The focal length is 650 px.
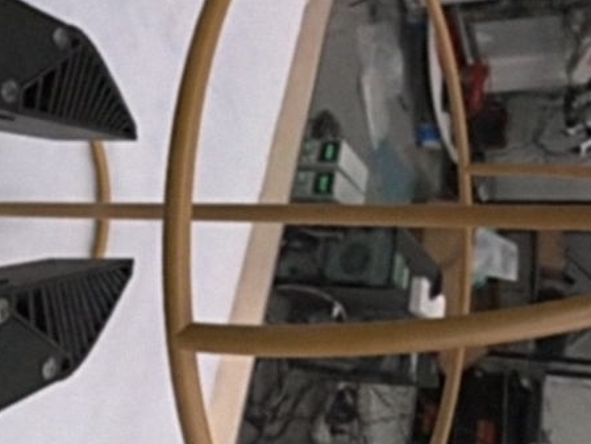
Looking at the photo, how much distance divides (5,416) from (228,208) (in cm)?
15.8

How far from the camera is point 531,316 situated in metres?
0.084

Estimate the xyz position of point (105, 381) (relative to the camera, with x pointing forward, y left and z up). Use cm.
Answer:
(32.5, 9.0, -7.4)

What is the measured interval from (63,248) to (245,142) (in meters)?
0.161

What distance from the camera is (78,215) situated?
0.212 m

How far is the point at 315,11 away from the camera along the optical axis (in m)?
0.562

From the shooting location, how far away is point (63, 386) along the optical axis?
30.3 centimetres

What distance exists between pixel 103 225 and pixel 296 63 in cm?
27.4

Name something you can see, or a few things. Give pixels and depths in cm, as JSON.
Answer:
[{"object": "brown wire hat stand", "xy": [281, 337], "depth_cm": 8.7}]

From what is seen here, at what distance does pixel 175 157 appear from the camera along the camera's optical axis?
3.59 inches

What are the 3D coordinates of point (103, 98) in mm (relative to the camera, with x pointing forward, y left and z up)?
(174, 51, 34)

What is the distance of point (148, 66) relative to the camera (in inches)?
13.50

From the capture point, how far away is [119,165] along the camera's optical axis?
32.7 centimetres

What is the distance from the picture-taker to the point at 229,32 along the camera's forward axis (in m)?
0.410
